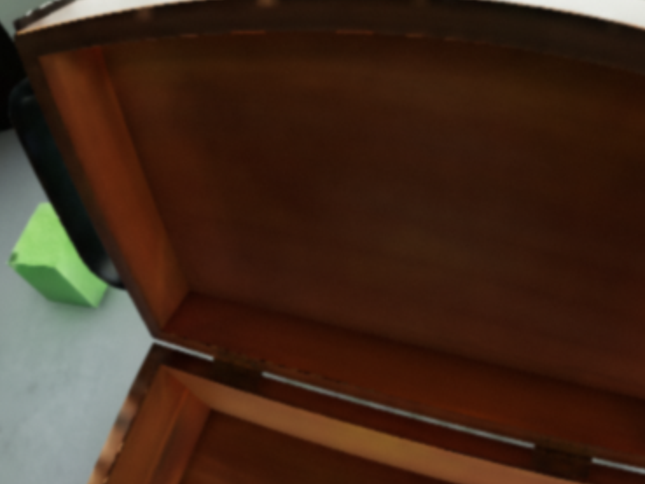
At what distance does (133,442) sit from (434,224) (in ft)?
0.494

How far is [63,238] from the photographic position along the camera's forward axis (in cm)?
28.7

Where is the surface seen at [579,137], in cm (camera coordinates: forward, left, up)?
(10.8, -6.0, 2.7)

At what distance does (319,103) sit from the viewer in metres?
0.133

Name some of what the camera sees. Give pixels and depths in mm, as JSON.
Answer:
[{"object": "wooden box", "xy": [537, 233], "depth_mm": 131}]

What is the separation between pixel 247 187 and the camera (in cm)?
16.3

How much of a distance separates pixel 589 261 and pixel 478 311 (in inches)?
1.69

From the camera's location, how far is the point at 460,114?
11.9 centimetres

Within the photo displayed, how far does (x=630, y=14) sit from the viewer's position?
0.073 metres

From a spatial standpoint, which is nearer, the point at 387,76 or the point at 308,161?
the point at 387,76

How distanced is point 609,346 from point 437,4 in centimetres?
12.2

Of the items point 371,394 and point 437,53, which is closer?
point 437,53

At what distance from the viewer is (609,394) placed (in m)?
0.155

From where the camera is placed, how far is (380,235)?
0.155 m

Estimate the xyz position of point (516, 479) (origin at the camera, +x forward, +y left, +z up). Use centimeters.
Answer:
(16.4, -7.3, -8.7)

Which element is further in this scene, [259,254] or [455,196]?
[259,254]

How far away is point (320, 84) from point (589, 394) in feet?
0.447

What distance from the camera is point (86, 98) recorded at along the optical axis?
145 millimetres
